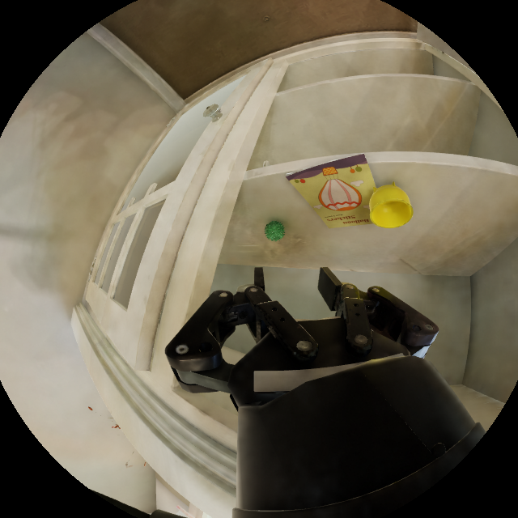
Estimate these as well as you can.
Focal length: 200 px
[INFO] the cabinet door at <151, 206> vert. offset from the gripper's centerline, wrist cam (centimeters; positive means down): -5.6
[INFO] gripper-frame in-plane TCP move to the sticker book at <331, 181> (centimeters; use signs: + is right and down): 6.4, -8.8
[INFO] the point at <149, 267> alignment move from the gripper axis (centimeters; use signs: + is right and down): -16.3, 1.1
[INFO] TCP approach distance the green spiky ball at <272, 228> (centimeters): 19.4
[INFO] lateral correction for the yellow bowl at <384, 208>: right
